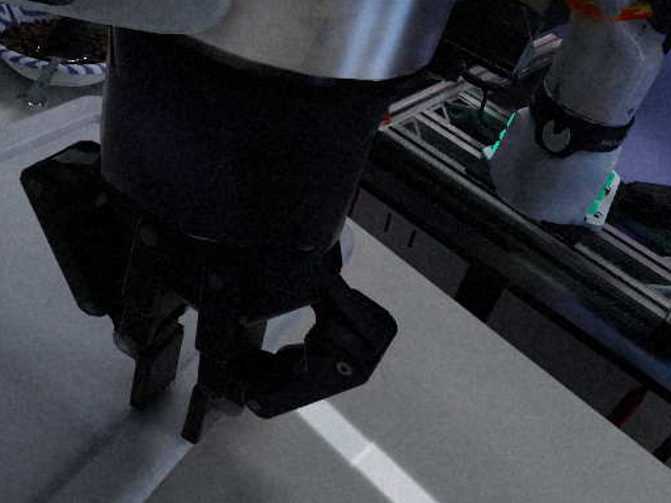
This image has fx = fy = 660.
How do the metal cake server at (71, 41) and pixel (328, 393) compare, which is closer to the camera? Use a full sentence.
For the metal cake server at (71, 41) versus pixel (328, 393), closer to the camera is pixel (328, 393).
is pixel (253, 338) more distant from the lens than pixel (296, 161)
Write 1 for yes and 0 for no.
1
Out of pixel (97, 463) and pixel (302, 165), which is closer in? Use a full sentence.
Comparing pixel (97, 463) and pixel (302, 165), the smaller distance from the camera belongs to pixel (302, 165).
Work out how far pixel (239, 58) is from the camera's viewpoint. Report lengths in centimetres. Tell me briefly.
The camera depth at pixel (239, 58) is 14.5cm.
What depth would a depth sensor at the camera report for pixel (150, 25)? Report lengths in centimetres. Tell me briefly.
In camera coordinates, pixel (150, 25) has a depth of 12.6cm.
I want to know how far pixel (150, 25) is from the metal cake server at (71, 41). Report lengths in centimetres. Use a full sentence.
A straight line from pixel (150, 25) to the metal cake server at (71, 41) would be 61.6cm long.
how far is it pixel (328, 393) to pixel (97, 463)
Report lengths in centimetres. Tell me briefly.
Measured point to point, pixel (328, 393) and pixel (97, 463) are 9.9cm apart.
